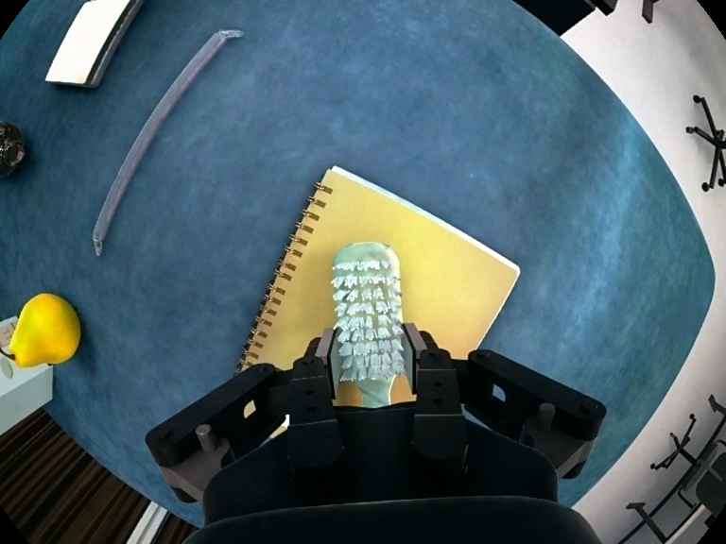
the yellow pear depth estimate (inches)	6
the wrapped straw depth estimate (inches)	7
EE-frame vertical error the wrapped straw (inches)	4 up
lateral correction for the yellow pear	left
